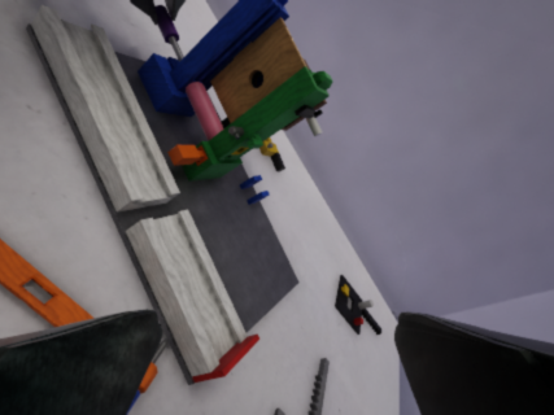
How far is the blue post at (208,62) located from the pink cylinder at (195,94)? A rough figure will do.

4cm

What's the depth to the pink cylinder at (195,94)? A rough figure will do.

36cm

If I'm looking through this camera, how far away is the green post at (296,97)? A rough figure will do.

29cm

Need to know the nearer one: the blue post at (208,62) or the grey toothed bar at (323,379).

the blue post

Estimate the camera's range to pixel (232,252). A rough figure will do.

38cm

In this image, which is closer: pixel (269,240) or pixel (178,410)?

pixel (178,410)

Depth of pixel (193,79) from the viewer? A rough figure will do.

36cm

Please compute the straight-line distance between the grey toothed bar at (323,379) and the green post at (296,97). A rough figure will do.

37cm

